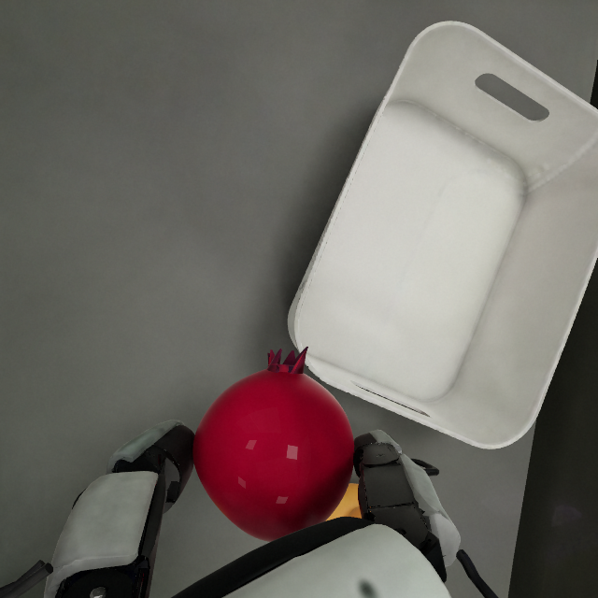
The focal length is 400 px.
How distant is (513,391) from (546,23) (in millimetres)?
378

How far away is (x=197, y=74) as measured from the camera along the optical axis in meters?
0.336

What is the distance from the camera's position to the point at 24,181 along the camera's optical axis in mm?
309

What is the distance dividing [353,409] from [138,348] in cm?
19.7

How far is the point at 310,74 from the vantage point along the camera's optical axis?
0.357 m

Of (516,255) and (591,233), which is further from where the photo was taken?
(516,255)

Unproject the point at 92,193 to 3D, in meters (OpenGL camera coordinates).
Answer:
(-0.166, 0.085, -0.320)

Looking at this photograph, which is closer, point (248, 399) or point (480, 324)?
point (248, 399)

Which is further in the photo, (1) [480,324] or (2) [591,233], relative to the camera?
(1) [480,324]

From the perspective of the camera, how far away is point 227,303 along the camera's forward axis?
342 mm

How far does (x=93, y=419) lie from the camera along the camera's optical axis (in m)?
0.321

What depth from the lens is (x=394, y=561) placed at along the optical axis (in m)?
0.089

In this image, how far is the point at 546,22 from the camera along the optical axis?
16.10 inches

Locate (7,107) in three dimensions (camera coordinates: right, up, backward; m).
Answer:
(-0.226, 0.148, -0.307)

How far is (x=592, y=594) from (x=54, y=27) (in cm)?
83.7

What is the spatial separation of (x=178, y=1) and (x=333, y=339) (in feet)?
1.038

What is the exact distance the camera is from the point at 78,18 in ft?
1.040
